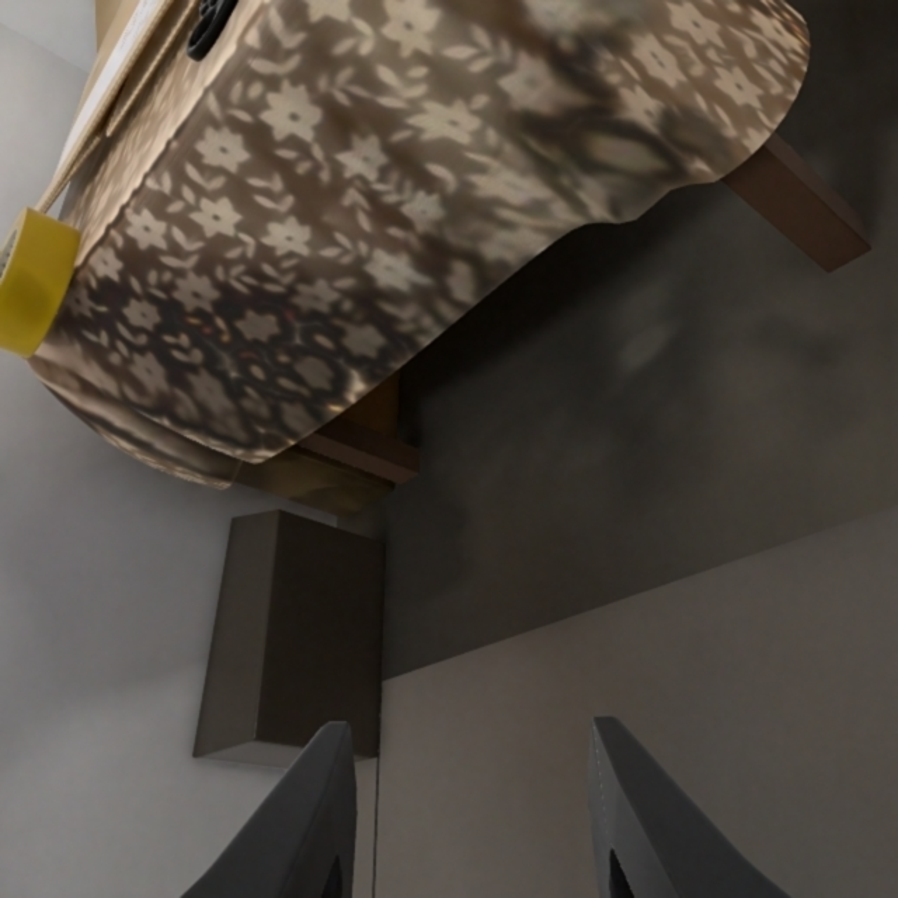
depth of point [602, 9]
In mm, please. Digits only.
Answer:
420
Is point [407, 13] less than 200 millimetres from where the fingers end? Reply YES or NO.
Answer:
NO
How far forward must the end effector still travel before its fingertips draw level with point [582, 69] in mm? Digits only.
Answer:
416
Which way should you move, and how far in each direction, so you point directly at point [582, 69] in mm? Digits only. Use signs: + is right and down.
Answer:
(69, -69)
Estimate the sideways and vertical offset of point [602, 9] from the gripper's line of sight. In mm, please. Digits only. Use signs: + is right and down.
Answer:
(74, -97)
